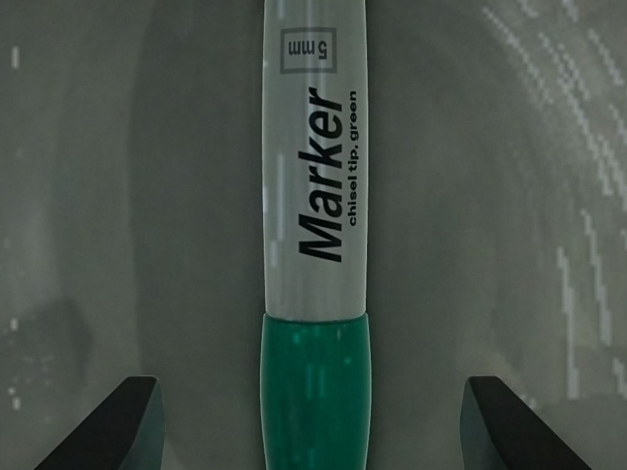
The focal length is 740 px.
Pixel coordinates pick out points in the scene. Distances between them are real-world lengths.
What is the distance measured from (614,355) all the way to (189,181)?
100 mm

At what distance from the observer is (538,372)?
16.5 centimetres

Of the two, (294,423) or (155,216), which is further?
(155,216)

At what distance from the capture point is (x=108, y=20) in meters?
0.157

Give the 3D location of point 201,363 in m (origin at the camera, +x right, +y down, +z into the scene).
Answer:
(-0.026, 0.030, 0.173)

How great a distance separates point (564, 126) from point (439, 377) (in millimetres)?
63

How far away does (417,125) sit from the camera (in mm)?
172

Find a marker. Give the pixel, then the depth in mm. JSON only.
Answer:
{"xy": [302, 192], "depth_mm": 136}

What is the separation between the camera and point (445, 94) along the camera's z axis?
0.560 feet

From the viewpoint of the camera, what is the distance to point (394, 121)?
17.2cm

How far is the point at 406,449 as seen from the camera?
17.0 centimetres

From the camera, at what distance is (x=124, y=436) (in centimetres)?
8.5

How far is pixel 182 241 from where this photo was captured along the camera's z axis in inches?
6.76

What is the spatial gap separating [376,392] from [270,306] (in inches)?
1.78

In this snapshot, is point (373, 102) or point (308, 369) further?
point (373, 102)

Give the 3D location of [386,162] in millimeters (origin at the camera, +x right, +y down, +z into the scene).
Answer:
(17, -17, 173)

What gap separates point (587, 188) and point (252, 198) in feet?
0.244
